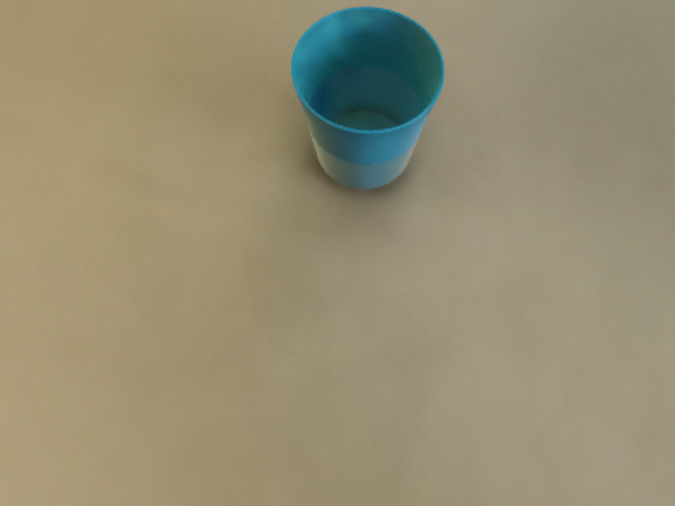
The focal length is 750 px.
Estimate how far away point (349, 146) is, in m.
0.38
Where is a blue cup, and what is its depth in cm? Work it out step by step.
Pixel: (355, 89)
Edge pixels: (347, 8), (401, 172)
Size in pixels = √((401 - 347)² + (172 - 8)²) = 173 px
True size ≈ 9.6 cm
Depth = focal length × true size / size in pixels = 750 × 9.6 / 173 = 41.6 cm
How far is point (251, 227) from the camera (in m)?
0.42
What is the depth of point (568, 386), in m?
0.39
